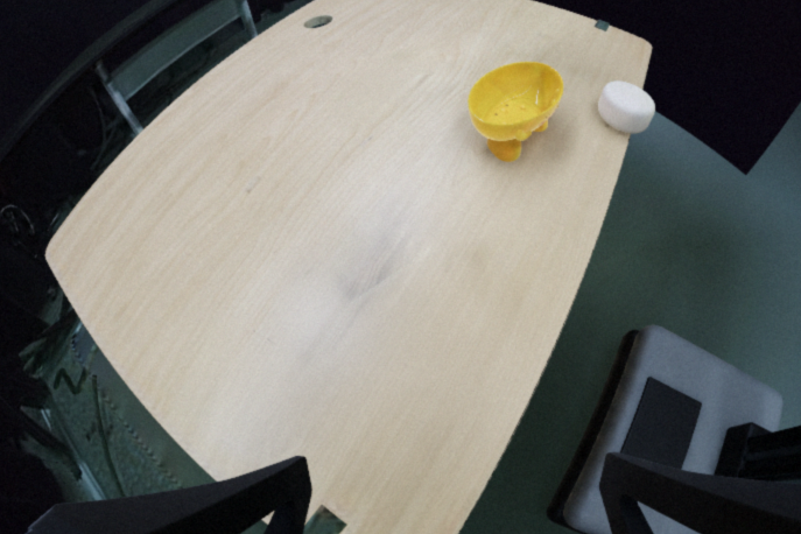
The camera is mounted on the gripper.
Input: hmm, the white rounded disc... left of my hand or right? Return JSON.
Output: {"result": "right"}
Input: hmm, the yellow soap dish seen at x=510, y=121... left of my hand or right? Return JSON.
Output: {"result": "right"}
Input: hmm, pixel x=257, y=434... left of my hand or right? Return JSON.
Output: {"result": "left"}
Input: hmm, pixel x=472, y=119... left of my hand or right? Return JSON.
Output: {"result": "right"}
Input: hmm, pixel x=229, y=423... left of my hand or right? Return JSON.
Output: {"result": "left"}
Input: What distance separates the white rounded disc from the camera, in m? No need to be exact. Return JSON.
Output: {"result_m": 0.37}
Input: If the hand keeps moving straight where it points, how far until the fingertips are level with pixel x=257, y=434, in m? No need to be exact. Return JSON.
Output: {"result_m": 0.13}
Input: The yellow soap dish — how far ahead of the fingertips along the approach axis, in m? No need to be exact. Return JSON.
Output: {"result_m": 0.28}
